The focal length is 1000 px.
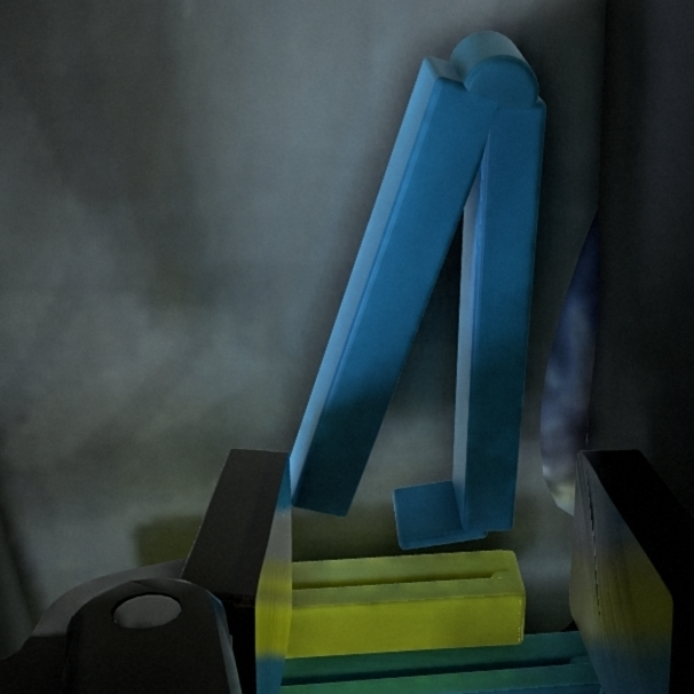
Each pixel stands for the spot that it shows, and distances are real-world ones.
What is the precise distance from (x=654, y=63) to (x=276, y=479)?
0.060 metres

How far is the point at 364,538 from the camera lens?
0.487 feet

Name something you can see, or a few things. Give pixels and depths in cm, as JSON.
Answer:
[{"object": "blue clip", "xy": [476, 139], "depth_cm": 10.3}, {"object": "yellow clip", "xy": [417, 621], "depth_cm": 13.5}]

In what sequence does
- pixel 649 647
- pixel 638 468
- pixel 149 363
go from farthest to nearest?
pixel 149 363
pixel 638 468
pixel 649 647

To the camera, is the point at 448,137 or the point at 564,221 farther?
the point at 564,221

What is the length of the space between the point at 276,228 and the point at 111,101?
0.080 ft

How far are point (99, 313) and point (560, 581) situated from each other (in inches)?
3.15

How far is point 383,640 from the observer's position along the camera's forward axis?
0.136 m

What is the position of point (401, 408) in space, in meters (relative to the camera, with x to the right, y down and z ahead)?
(0.008, 0.008, 0.138)

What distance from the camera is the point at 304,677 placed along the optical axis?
0.474 feet

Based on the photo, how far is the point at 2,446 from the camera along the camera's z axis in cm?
14.1

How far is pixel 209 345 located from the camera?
0.438 feet

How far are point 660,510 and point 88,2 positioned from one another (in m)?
0.083

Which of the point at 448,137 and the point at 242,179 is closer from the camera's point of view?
the point at 448,137

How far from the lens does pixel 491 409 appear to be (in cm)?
11.7

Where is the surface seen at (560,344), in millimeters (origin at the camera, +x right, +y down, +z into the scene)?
(28, 0, 133)

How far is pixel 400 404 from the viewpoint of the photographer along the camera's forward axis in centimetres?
13.8

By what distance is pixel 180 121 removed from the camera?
0.120 m
